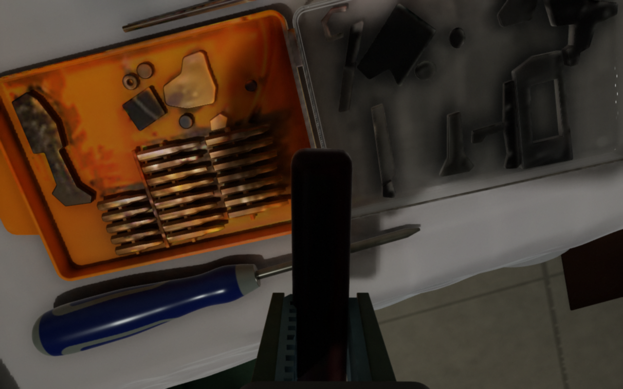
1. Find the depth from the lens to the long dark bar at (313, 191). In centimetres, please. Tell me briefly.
Close to 11.9 cm.
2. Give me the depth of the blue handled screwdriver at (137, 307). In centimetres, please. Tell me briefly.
About 20.3 cm.
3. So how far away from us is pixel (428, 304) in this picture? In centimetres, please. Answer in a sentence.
I'd say 107.5 cm.
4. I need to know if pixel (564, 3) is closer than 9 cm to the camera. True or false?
False.
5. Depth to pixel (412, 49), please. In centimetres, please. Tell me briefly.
About 18.3 cm from the camera.
